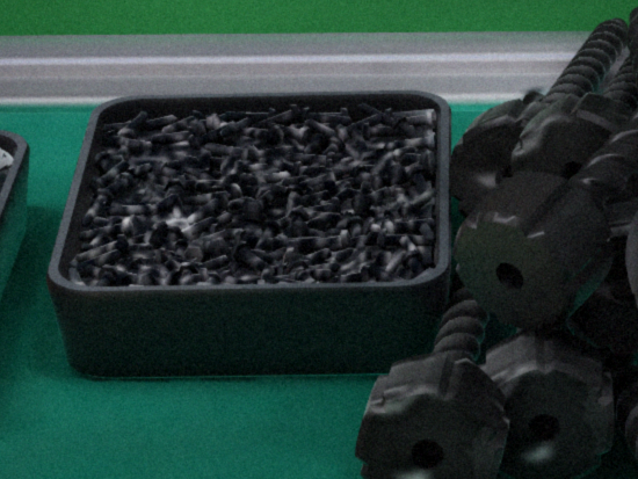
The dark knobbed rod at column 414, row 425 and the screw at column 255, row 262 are 8.4cm apart.
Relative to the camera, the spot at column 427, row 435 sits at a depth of 50.2cm.
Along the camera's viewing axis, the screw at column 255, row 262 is 57.5cm out.
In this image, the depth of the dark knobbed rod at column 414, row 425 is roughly 50.2cm.
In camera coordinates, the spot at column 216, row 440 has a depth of 55.0cm.
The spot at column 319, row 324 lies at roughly 56.3cm from the camera.
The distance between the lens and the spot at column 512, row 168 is 56.5cm.
